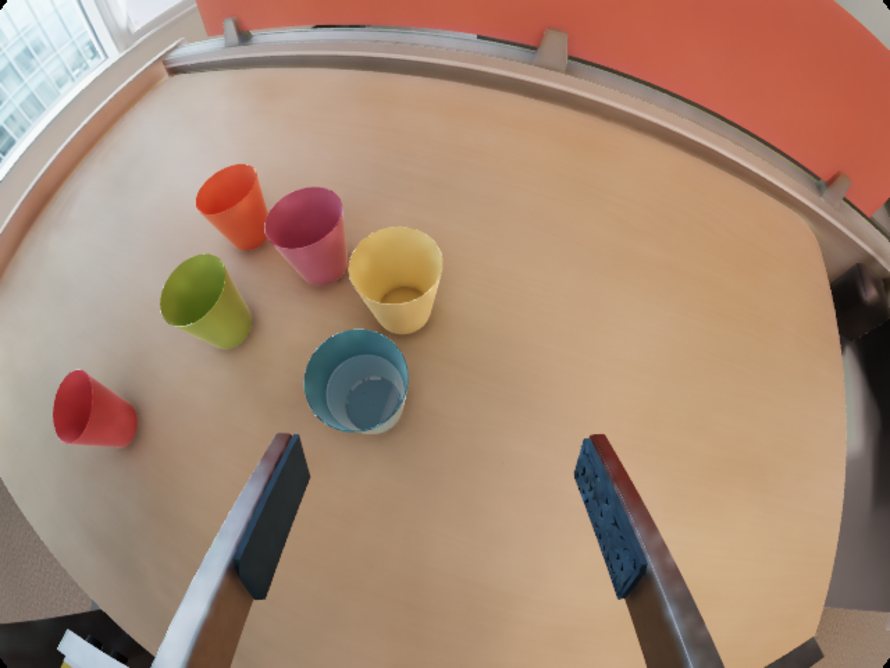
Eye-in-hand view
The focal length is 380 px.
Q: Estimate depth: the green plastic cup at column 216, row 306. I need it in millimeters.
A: 282 millimeters
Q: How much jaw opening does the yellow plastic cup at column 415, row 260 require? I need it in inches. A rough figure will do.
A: 3 inches
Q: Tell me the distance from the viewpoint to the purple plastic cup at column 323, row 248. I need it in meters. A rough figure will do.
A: 0.32 meters
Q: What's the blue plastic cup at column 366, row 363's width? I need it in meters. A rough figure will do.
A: 0.08 meters
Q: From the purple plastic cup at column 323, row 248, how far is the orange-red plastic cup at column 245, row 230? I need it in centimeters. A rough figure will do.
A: 12 centimeters
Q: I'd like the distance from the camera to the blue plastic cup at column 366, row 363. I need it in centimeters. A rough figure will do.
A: 30 centimeters
